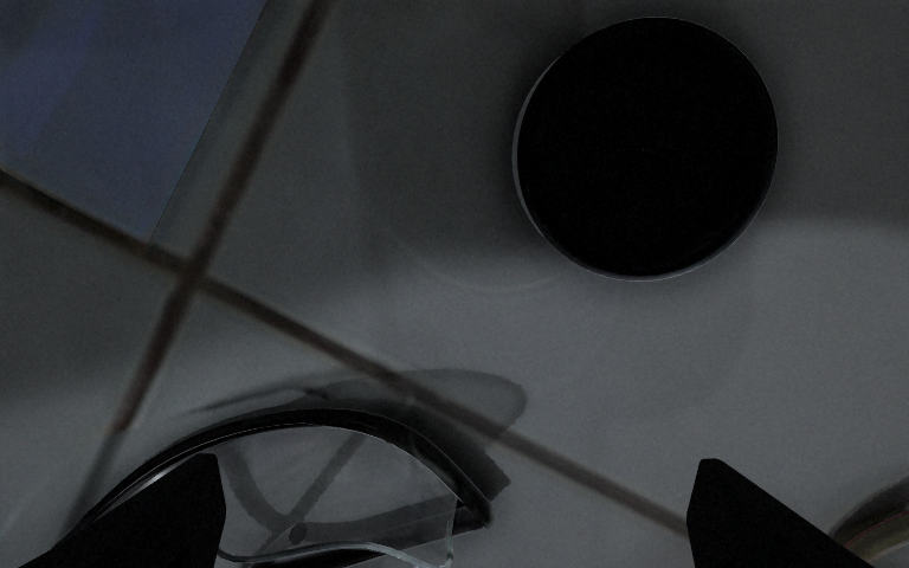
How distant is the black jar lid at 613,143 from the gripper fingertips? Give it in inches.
~4.3 in
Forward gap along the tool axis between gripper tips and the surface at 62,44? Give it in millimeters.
~100 mm
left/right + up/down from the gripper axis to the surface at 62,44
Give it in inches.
Left by 4.1 in, up by 2.1 in
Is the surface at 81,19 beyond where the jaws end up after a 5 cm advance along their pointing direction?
Yes
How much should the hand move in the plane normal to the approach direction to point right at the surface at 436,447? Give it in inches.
Left by 0.3 in, down by 2.0 in
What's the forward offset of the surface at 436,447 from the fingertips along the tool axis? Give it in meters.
~0.067 m
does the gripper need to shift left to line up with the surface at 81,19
Yes
